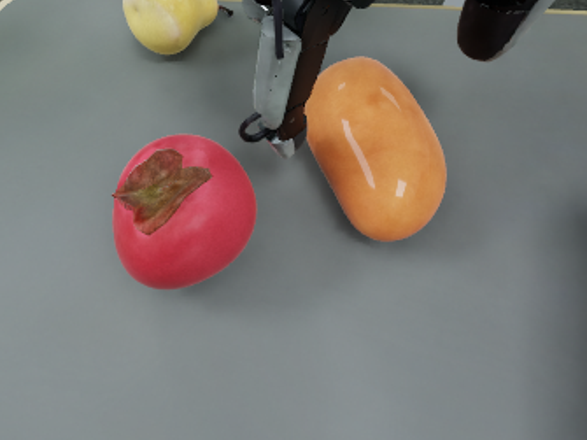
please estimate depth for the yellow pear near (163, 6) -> around 0.250 m
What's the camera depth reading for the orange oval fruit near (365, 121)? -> around 0.199 m
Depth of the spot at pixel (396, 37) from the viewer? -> around 0.305 m
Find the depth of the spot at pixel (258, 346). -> around 0.203 m
